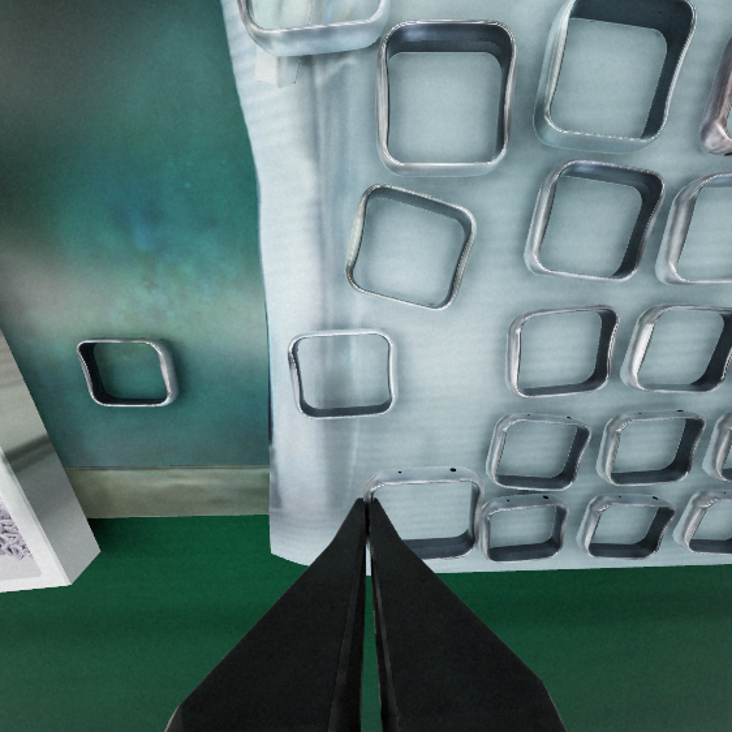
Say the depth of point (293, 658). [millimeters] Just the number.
36
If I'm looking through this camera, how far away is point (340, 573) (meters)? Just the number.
0.055
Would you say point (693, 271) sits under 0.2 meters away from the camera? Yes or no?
yes
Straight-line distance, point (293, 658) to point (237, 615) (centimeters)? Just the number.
27.5
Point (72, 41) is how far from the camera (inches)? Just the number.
5.1
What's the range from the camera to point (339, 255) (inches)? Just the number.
4.5
